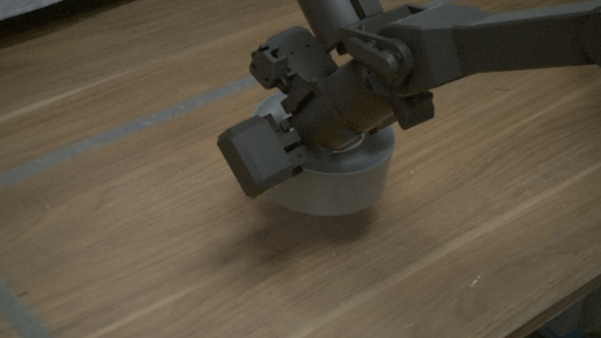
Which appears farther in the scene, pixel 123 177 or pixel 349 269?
pixel 123 177

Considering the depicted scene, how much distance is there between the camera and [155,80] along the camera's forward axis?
1287 millimetres

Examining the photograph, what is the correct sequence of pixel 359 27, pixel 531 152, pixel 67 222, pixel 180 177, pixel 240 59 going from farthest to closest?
pixel 240 59 → pixel 531 152 → pixel 180 177 → pixel 67 222 → pixel 359 27

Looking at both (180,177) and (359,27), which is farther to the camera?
(180,177)

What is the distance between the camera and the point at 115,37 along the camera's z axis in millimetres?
1360

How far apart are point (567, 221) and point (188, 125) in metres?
0.42

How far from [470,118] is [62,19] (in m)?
0.52

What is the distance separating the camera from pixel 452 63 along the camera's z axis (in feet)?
2.59

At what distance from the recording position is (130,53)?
1.33 meters

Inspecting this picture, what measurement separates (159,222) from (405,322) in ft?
0.87

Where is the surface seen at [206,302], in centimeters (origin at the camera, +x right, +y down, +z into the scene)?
(-8.5, 12.1, 99.1)

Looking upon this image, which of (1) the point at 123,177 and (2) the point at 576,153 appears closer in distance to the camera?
(1) the point at 123,177

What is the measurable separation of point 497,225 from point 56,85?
52.7cm

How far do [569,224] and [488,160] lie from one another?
4.96 inches

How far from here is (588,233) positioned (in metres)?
1.11

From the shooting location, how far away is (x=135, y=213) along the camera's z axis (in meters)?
1.09

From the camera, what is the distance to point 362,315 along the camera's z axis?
0.99 meters

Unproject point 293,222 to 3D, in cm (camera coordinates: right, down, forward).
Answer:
(-0.7, 5.4, 109.2)

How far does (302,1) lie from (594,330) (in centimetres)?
152.4

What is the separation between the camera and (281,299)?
1.00 meters

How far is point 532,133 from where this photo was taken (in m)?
1.25

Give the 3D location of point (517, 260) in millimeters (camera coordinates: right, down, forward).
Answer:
(213, 90, 1071)

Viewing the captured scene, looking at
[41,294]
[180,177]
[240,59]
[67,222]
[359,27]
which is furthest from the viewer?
[240,59]
